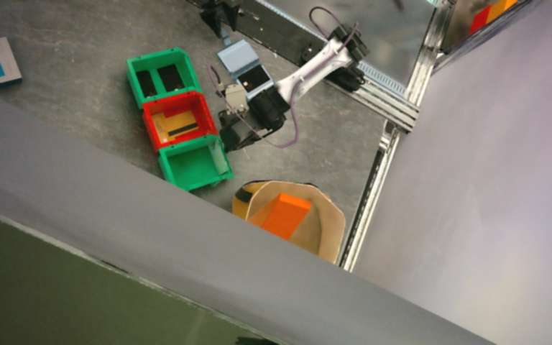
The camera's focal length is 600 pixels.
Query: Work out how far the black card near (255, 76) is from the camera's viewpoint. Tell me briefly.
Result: That's 5.5 ft.
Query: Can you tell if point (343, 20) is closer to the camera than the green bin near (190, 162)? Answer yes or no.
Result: No
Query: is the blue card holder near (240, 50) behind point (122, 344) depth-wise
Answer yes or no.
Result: No
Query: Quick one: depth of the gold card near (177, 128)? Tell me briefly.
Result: Looks like 5.2 ft.
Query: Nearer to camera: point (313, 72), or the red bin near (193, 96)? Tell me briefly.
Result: Point (313, 72).
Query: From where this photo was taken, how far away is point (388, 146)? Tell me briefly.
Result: Looks like 6.1 ft.
